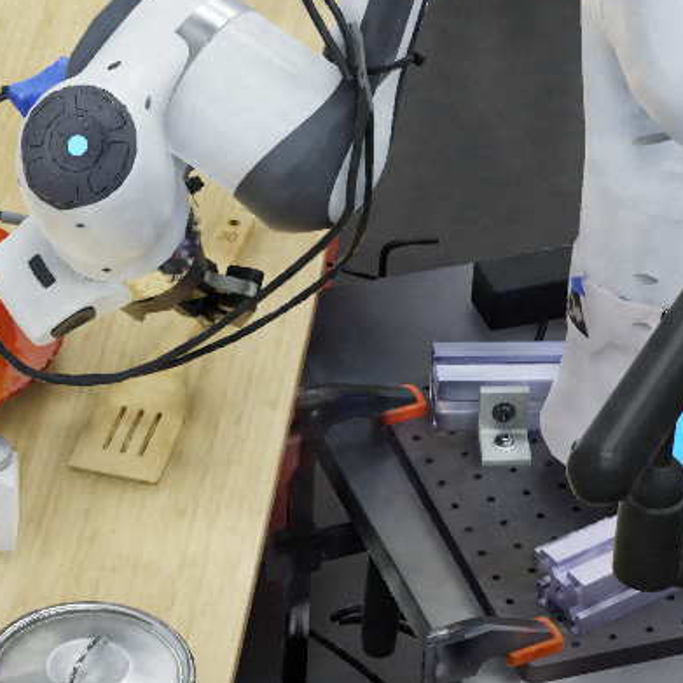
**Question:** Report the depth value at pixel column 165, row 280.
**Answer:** approx. 2.19 metres

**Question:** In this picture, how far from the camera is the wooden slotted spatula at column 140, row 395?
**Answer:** approx. 2.35 metres

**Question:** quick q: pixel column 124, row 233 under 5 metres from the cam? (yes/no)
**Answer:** yes

